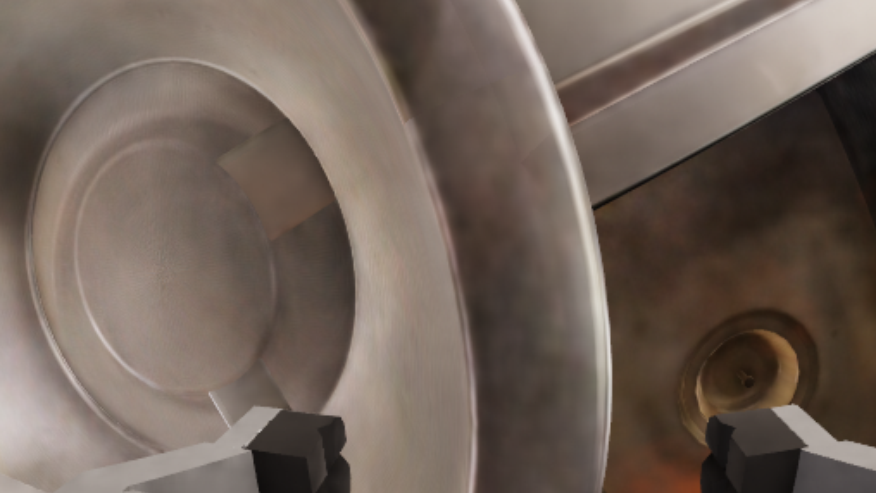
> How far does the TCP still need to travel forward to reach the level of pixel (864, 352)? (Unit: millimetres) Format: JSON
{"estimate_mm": 292}
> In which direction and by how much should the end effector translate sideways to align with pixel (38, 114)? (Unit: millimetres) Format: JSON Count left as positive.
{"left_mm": 202}
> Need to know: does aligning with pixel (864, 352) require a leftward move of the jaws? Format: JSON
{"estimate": false}
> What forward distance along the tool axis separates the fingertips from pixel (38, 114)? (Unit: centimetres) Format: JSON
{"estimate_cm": 9.7}
